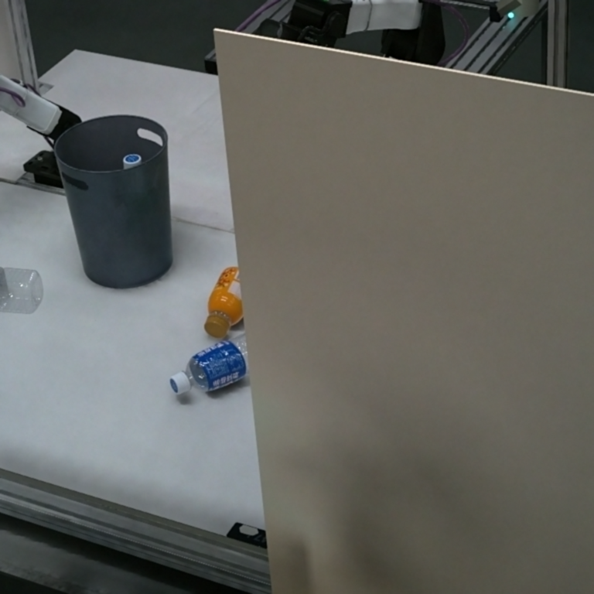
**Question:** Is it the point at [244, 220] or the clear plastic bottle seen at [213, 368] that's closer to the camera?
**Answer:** the point at [244, 220]

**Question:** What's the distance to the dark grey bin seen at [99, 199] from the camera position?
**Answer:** 295 cm

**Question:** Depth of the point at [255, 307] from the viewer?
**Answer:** 205 cm

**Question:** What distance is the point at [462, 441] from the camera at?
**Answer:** 201 cm

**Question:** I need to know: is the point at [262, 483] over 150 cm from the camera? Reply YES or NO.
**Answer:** YES

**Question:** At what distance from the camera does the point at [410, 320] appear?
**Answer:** 195 cm

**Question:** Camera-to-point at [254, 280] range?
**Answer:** 202 cm

